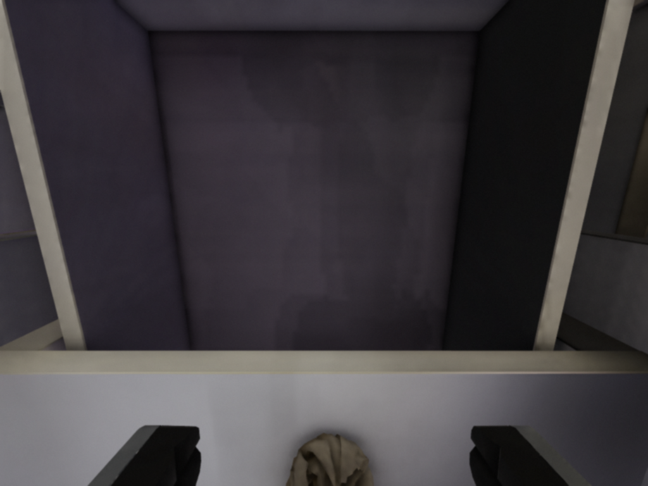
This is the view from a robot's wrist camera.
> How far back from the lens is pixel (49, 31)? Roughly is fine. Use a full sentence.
In camera coordinates, pixel (49, 31) has a depth of 17 centimeters.
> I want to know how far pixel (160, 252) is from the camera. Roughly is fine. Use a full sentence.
The camera's distance to pixel (160, 252) comes out to 28 centimeters.
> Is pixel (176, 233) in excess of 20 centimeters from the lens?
yes
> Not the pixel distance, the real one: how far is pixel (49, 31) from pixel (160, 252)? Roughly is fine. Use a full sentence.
The distance from pixel (49, 31) to pixel (160, 252) is 20 centimeters.
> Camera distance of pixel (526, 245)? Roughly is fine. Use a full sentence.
Measured from the camera, pixel (526, 245) is 20 centimeters away.
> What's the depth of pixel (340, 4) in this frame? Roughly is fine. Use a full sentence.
In camera coordinates, pixel (340, 4) has a depth of 22 centimeters.
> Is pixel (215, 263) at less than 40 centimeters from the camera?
yes
